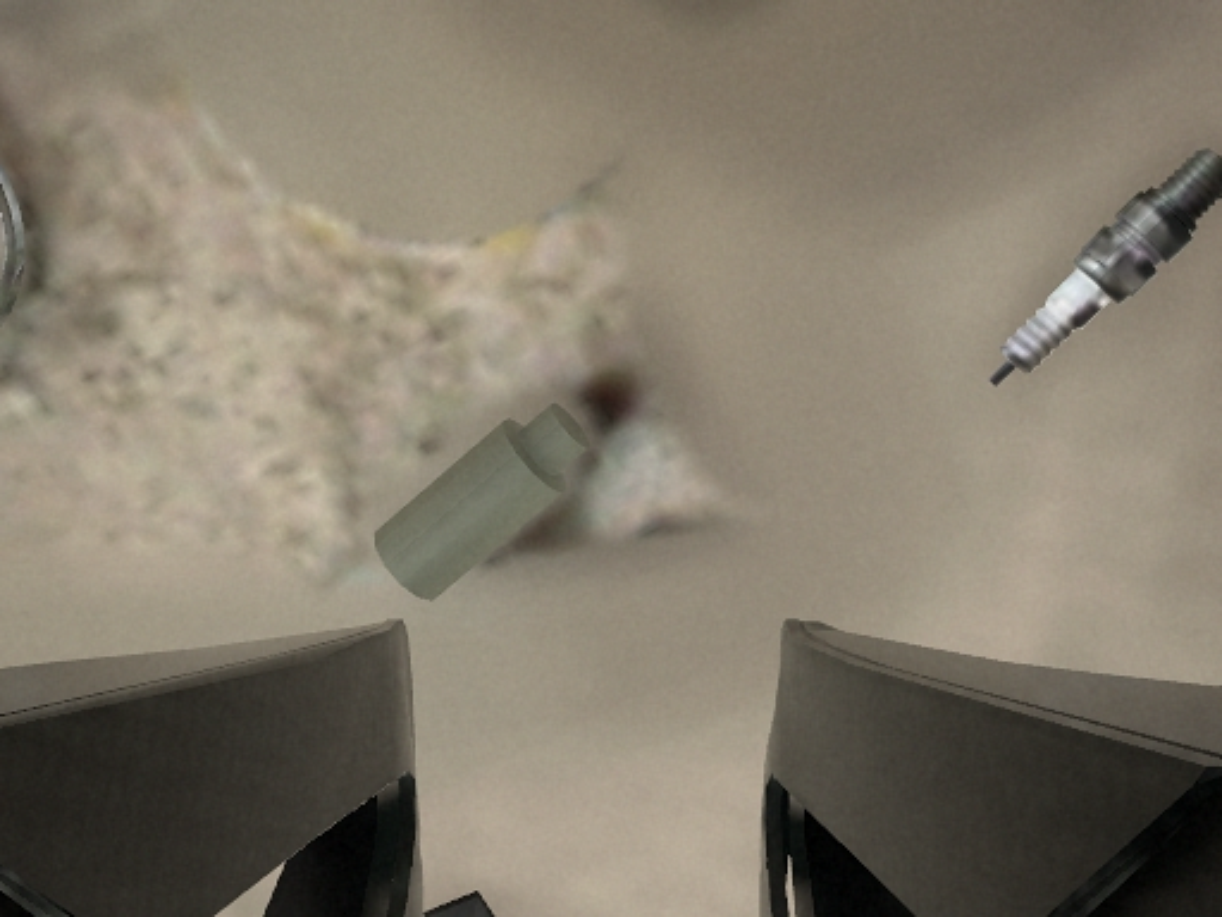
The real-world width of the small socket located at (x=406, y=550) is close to 1.0 inches.
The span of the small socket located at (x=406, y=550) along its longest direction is 2.6 inches.
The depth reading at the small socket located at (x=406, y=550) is 13.2 inches.
